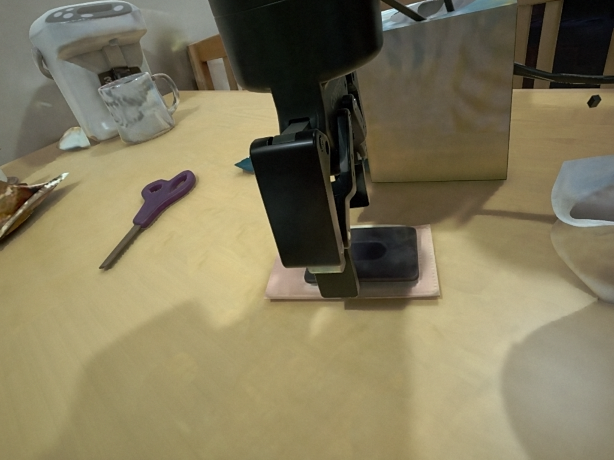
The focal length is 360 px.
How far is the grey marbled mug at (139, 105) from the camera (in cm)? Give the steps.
Actual size ≈ 13.8 cm
Endpoints: (113, 119), (177, 88)
Apparent size = √((177 − 113)² + (119 − 88)²) = 71 px
Distance from the camera = focal length × actual size / apparent size = 360 × 13.8 / 71 = 70.0 cm
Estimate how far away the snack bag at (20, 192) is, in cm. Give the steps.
Actual size ≈ 4.9 cm
Endpoints: (9, 182), (36, 207)
Apparent size = √((36 − 9)² + (207 − 182)²) = 37 px
Distance from the camera = focal length × actual size / apparent size = 360 × 4.9 / 37 = 47.7 cm
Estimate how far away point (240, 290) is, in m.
0.27
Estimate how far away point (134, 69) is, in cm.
78.6
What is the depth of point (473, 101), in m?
0.27
